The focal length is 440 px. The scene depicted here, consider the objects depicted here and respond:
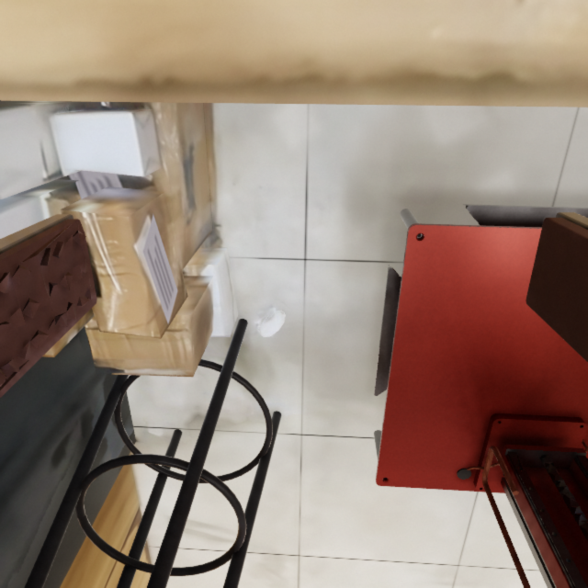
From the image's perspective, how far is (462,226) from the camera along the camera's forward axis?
68.0cm

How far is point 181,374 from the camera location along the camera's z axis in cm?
81.3

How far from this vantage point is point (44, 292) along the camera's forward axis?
0.079m

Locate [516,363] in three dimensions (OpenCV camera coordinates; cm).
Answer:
(39.2, 12.2, 77.9)

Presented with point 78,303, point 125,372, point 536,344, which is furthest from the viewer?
point 125,372

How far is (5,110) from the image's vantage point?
0.488 metres

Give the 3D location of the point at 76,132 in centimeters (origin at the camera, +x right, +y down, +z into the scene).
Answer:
(-28.8, -21.4, 58.7)

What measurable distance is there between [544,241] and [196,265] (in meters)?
0.854

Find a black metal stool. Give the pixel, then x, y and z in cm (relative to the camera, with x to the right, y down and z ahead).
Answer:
(197, 464), at (-16.0, 28.1, 72.9)

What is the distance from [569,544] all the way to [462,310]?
1.258 ft

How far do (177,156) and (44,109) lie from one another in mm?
209

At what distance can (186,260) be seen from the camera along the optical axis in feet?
2.586

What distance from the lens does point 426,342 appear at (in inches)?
30.36

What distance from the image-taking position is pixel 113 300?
0.620m

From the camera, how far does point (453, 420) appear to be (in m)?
0.841

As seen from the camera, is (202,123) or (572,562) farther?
(202,123)

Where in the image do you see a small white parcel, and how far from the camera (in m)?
[93,137], 0.588 m

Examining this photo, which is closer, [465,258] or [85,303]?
[85,303]

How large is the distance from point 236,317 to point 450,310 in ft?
1.647
